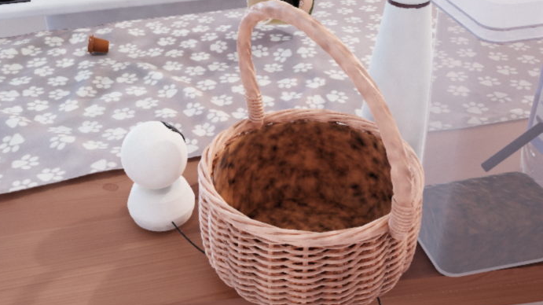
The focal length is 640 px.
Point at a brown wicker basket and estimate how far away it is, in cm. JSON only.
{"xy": [328, 253], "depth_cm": 50.9}
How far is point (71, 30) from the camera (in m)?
1.126
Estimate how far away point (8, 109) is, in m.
0.896
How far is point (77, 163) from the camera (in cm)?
77.7
